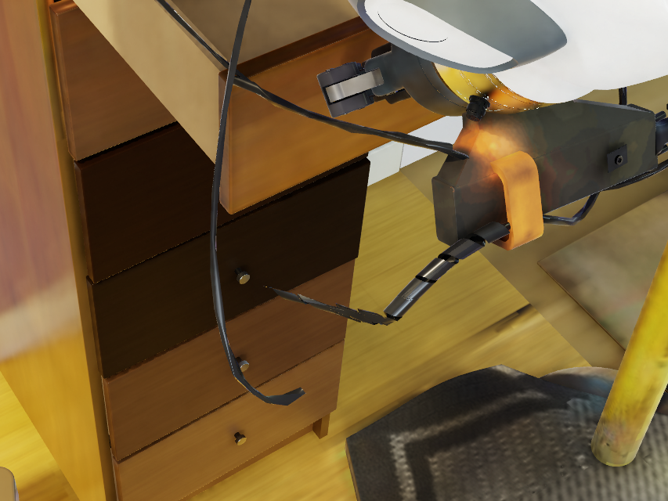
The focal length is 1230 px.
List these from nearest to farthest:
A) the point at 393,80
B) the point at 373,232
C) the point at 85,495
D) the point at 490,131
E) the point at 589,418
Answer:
the point at 490,131 → the point at 393,80 → the point at 85,495 → the point at 589,418 → the point at 373,232

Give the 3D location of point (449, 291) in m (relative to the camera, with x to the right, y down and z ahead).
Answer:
(0.197, 0.070, 2.092)

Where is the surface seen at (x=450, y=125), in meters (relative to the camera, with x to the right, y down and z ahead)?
(0.215, -0.231, 2.274)

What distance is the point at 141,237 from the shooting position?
126.0 cm

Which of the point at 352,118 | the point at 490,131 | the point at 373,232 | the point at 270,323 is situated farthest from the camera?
the point at 373,232

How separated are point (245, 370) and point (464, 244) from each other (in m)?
0.963

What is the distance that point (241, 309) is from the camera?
4.820 feet

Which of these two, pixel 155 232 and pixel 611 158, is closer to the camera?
pixel 611 158

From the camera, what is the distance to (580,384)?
76.68 inches

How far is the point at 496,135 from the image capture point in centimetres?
65.2

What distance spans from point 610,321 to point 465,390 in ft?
1.024

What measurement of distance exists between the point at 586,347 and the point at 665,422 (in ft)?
0.670

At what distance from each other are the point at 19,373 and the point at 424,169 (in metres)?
0.858

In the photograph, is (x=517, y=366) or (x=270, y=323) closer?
(x=270, y=323)

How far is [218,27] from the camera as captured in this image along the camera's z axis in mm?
969

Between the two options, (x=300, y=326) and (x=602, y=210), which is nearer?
(x=300, y=326)

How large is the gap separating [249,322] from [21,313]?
311 mm

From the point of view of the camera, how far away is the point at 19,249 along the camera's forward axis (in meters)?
1.440

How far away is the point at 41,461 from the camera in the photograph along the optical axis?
182.6 centimetres

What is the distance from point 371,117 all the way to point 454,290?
1.227 m

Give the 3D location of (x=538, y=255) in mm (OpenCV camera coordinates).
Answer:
(358, 9, 2159)

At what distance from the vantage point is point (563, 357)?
6.626 feet

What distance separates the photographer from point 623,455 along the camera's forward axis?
70.58 inches
